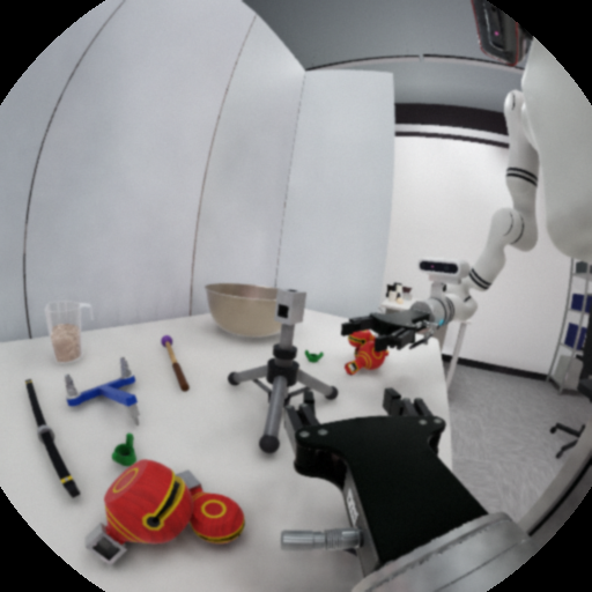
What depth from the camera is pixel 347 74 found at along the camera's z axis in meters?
0.747

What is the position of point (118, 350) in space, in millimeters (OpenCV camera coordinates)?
(-293, 91, 319)

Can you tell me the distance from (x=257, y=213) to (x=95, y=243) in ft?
1.694

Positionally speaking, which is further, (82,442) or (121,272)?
(121,272)

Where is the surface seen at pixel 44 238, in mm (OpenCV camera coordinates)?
(-447, -102, 255)

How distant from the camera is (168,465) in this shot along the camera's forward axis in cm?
14.6

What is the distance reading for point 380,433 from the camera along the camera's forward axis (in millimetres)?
110

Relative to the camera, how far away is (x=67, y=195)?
276mm

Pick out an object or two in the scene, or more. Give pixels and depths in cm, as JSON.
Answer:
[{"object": "largest block", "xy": [150, 503], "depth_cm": 7.3}, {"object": "smallest block", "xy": [224, 515], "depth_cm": 9.6}, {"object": "clear grain cup", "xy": [59, 320], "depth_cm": 21.7}, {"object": "wing nut", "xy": [128, 460], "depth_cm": 12.8}, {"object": "tripod", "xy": [285, 308], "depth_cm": 24.9}, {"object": "mallet", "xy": [165, 341], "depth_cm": 36.7}]

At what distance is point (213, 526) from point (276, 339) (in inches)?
17.09

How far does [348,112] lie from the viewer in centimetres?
77.8

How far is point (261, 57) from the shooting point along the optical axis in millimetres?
552

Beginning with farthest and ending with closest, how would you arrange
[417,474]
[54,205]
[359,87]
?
1. [359,87]
2. [54,205]
3. [417,474]

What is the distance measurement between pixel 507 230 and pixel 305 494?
481 mm

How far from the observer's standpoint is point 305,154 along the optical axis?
0.849m

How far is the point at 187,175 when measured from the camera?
0.497m

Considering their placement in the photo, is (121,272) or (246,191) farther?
(246,191)

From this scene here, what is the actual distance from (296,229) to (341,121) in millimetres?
496
